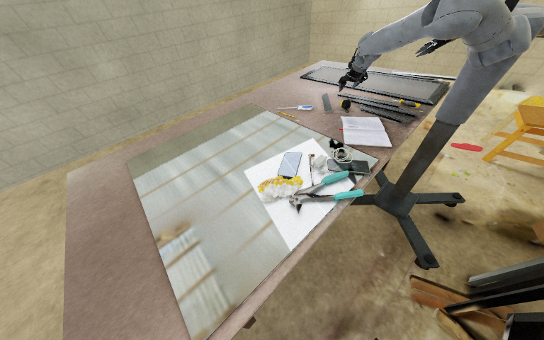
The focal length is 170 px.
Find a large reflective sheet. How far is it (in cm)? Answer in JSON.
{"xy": [215, 176], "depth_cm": 81.3}
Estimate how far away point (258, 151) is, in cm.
90.6
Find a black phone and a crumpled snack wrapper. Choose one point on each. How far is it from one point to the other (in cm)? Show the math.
Black phone: at (363, 169), depth ≈ 72.8 cm
Crumpled snack wrapper: at (287, 185), depth ≈ 69.3 cm
Difference across the image ≈ 33.4 cm
Depth difference = 72.8 - 69.3 = 3.5 cm
Straight-line distance = √(difference across the image² + depth difference²) = √(33.4² + 3.5²) = 33.6 cm
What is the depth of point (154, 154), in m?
1.00
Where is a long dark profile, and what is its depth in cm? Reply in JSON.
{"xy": [373, 100], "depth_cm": 114.8}
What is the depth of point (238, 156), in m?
0.90
